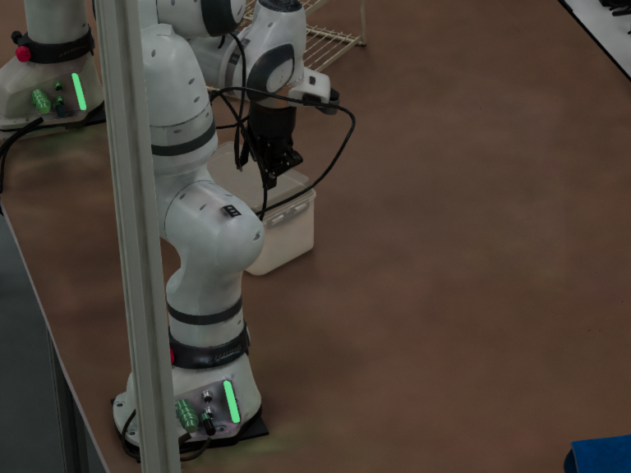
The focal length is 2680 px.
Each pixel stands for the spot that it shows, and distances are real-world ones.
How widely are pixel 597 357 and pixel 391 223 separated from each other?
0.528 meters

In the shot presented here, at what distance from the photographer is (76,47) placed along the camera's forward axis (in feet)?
15.832

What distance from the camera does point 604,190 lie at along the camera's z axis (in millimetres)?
4592

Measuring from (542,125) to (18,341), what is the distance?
1365mm

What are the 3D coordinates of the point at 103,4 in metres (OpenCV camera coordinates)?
(-0.226, -0.248, 2.860)

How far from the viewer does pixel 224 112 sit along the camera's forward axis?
16.069 feet

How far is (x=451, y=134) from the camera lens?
4787 mm

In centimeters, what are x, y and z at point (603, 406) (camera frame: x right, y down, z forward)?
(43.4, 25.7, 404.6)

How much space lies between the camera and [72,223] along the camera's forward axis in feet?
15.038

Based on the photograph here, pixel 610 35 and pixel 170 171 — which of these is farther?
pixel 610 35

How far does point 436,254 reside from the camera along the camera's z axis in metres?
4.441

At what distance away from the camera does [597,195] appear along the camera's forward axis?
4.579 metres

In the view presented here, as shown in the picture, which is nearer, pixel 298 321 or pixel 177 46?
pixel 177 46

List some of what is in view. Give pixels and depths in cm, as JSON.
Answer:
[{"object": "white wire rack", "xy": [321, 68], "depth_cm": 498.6}]

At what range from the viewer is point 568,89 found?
16.106ft

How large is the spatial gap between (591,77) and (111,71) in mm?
2170

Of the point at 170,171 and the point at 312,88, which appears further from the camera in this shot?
the point at 312,88

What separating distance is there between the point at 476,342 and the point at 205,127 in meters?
0.677
